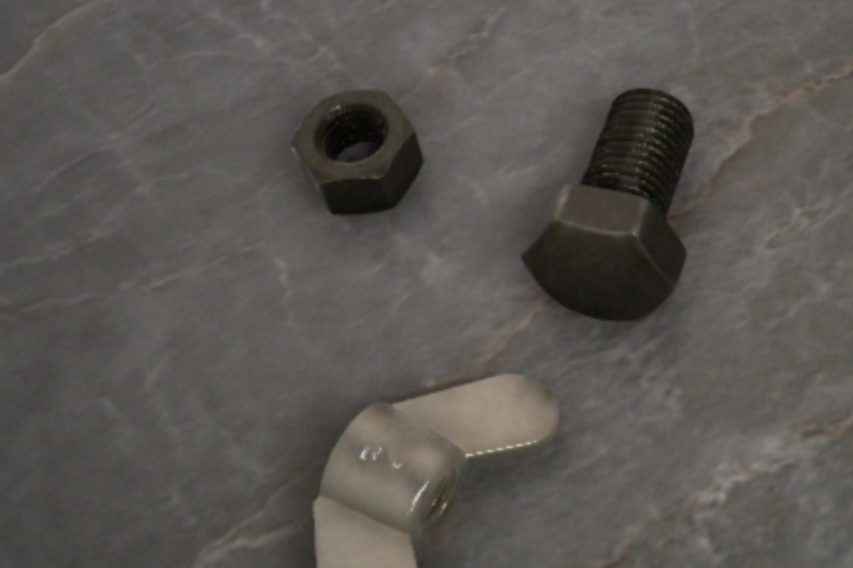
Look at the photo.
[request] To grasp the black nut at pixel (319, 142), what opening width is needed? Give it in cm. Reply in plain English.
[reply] Edge to edge, the black nut at pixel (319, 142) spans 2.2 cm.
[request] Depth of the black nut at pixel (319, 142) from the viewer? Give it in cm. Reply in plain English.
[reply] The depth of the black nut at pixel (319, 142) is 26.3 cm.
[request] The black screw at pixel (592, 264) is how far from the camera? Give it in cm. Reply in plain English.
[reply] In camera coordinates, the black screw at pixel (592, 264) has a depth of 23.5 cm.
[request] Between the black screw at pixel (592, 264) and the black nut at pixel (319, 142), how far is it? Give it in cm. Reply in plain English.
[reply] distance from the black nut at pixel (319, 142) to the black screw at pixel (592, 264) is roughly 6.1 cm
